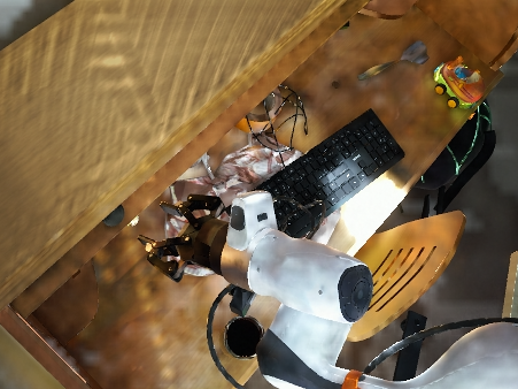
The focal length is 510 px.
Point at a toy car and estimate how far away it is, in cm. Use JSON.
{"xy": [449, 82], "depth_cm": 120.1}
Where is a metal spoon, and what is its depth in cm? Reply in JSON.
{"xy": [422, 55], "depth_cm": 124.6}
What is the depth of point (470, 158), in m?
1.702
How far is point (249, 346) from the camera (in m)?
0.955
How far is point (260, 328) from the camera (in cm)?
90.2
